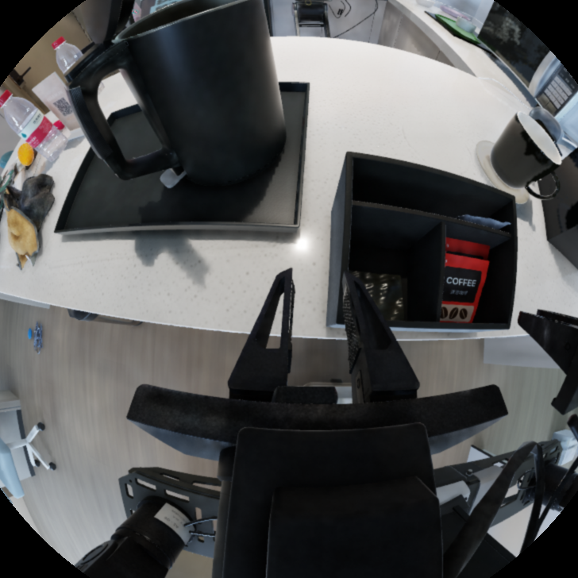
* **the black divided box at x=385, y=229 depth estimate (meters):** 0.179
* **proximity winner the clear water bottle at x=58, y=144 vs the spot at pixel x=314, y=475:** spot at pixel x=314, y=475
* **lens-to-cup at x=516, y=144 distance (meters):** 0.166
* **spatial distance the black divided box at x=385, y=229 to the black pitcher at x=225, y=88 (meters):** 0.163
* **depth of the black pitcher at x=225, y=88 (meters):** 0.128
